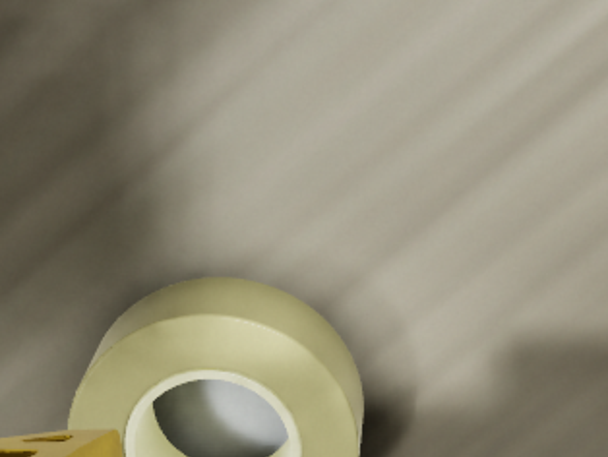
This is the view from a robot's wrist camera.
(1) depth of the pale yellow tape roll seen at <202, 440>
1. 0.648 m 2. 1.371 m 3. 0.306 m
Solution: 3
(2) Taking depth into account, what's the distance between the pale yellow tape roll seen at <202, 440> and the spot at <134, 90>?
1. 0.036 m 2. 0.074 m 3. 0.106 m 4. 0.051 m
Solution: 2
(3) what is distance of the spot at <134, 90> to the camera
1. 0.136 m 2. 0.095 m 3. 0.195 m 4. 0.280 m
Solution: 4
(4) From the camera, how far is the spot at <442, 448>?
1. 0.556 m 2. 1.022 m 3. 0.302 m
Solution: 3
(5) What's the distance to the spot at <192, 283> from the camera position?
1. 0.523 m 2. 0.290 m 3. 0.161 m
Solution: 2
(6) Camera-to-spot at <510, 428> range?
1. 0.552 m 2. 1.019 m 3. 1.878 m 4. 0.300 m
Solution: 4
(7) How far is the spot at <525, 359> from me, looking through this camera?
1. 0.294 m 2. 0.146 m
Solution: 1
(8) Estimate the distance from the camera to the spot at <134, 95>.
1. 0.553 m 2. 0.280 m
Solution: 2
